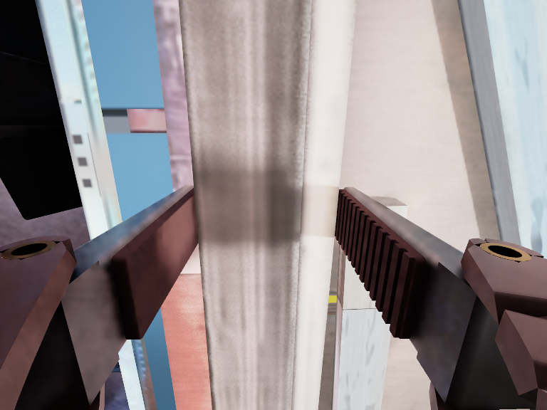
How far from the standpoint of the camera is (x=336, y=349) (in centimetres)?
24.1

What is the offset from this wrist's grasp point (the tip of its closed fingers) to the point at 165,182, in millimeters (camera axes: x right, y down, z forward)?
(-90, -21, 112)

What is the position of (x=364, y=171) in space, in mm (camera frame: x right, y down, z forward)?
(70, -26, 200)

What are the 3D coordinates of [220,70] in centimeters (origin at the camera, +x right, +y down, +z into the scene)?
(-1.6, -4.2, 8.0)

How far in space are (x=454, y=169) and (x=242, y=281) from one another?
7.49 inches

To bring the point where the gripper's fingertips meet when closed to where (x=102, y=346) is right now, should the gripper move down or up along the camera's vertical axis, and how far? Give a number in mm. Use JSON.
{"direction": "down", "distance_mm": 24}

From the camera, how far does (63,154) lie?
751mm

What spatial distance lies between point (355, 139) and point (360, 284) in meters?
0.11

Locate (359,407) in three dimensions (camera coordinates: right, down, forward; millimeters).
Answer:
(83, 195, 249)

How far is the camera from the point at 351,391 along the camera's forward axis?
0.24 meters

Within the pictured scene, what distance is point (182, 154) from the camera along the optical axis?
19.4cm

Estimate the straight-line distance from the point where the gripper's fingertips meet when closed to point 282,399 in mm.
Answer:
93

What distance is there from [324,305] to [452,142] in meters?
0.16

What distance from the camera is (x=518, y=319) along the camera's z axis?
0.085 feet

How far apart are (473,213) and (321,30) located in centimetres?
20.6

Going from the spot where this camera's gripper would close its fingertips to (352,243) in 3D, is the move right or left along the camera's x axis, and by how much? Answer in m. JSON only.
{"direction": "right", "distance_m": 0.028}

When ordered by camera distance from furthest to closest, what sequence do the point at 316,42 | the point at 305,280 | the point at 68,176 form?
the point at 68,176 > the point at 305,280 > the point at 316,42

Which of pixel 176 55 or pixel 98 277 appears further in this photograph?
pixel 176 55

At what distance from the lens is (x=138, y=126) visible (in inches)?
8.07

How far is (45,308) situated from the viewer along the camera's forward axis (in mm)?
29

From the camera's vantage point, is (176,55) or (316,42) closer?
(316,42)

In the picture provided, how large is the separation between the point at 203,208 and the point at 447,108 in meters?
0.19

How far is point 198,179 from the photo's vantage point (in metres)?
0.09

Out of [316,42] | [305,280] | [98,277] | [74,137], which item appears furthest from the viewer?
[74,137]

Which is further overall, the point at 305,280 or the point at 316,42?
the point at 305,280

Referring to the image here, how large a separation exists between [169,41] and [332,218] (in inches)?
6.34

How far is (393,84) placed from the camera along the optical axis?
0.18 meters
